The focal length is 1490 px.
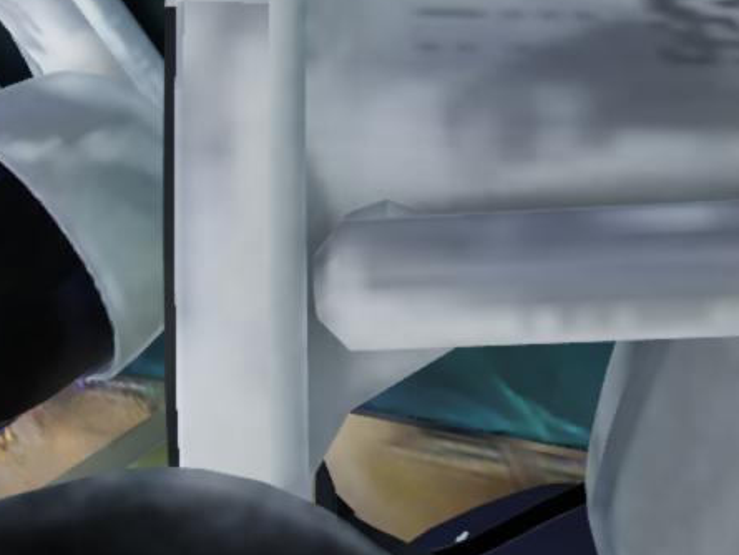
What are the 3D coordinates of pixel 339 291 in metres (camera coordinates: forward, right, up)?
(0.146, -0.003, -0.001)

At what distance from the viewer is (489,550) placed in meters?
0.259

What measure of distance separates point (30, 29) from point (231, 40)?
401mm

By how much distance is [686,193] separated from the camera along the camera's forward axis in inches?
6.03

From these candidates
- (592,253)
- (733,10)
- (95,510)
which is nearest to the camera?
(95,510)

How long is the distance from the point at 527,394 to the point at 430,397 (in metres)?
0.051

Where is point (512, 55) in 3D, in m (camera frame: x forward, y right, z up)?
(0.156, 0.015, 0.023)

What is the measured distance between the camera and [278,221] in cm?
14.3

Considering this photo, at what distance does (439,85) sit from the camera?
151 mm

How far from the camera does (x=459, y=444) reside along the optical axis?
511 mm

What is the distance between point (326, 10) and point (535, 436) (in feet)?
1.130

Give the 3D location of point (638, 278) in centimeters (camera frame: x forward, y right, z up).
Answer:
(14.3, 2.6, 0.0)

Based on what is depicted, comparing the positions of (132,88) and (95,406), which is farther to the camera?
(95,406)

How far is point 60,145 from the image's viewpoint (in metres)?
0.490

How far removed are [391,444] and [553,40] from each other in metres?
0.396

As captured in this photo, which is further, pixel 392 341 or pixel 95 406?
pixel 95 406

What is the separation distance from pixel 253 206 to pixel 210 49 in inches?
0.62

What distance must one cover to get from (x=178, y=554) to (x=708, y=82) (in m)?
0.114

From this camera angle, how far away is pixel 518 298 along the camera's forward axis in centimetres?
14.6

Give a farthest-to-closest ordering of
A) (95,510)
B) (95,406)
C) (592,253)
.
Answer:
(95,406)
(592,253)
(95,510)

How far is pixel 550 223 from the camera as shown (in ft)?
0.478

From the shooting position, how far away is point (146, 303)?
0.506 m
